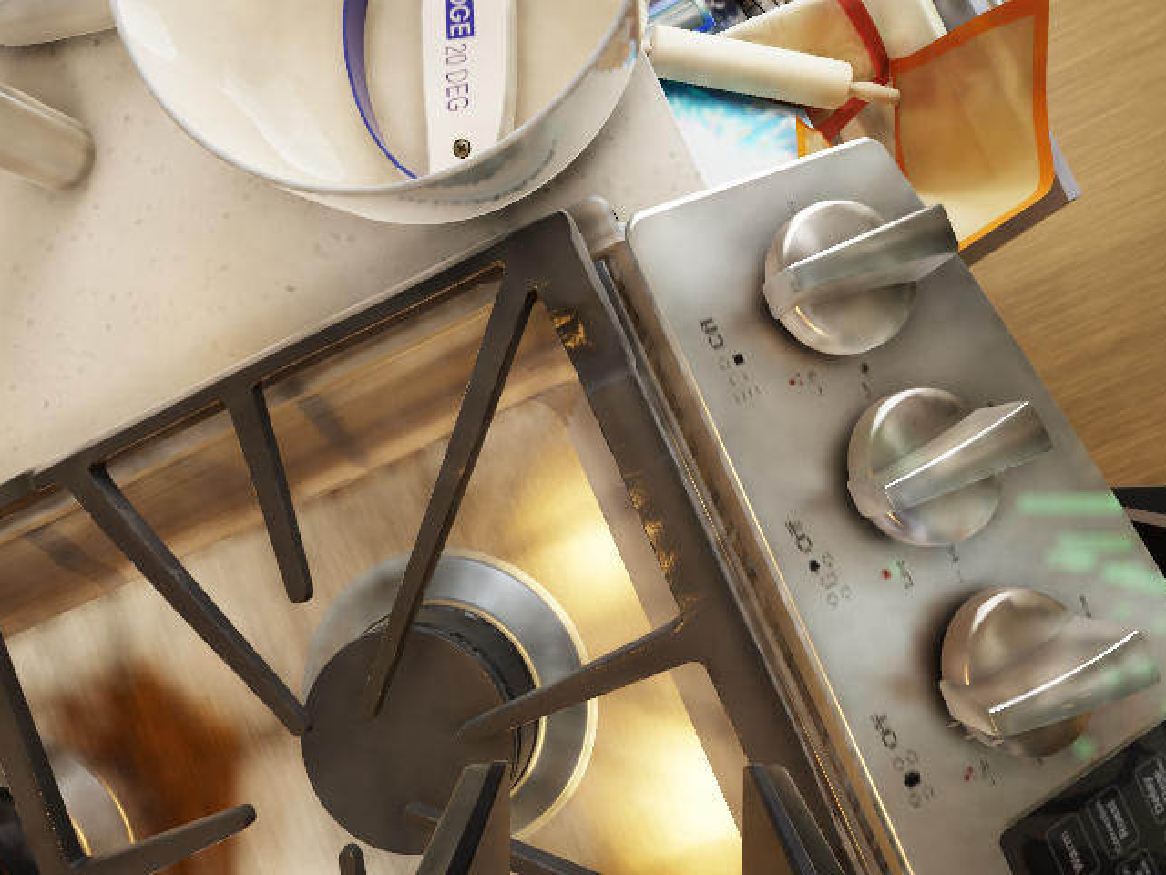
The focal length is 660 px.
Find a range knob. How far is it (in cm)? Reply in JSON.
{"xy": [937, 478], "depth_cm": 18.8}
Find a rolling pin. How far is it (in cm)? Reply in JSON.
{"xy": [809, 72], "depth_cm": 85.3}
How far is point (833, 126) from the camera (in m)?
0.943
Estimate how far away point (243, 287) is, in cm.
27.4
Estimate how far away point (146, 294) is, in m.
0.280
